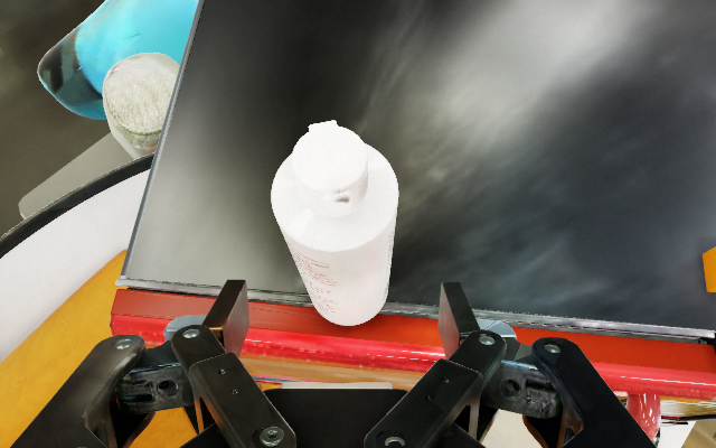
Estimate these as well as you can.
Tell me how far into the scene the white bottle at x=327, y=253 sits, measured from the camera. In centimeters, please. Looks like 19.0 cm.
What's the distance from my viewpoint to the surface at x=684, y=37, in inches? Around 15.7 in.
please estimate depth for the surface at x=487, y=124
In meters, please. Depth: 0.372 m.
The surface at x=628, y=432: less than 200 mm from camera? Yes.
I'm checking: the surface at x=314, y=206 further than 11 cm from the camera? Yes.
